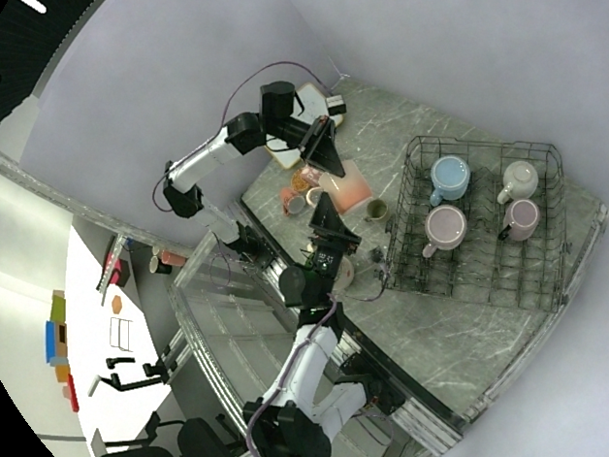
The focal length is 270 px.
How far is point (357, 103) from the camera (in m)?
1.02
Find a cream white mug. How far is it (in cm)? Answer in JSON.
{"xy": [517, 185], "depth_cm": 56.0}
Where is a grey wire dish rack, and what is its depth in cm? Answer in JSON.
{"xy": [561, 299], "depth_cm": 41.7}
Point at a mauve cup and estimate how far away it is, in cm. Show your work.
Location: (444, 222)
Edge pixels: (444, 249), (447, 204)
Size in the image = sqrt((447 - 444)^2 + (249 - 204)^2) = 45 px
True size: about 10.8 cm
Distance = focal length * true size / size in the image = 270 * 10.8 / 45 = 64.8 cm
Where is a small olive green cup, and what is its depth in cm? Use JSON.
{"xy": [377, 207], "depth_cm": 79.3}
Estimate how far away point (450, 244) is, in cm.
58.1
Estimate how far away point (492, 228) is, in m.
0.63
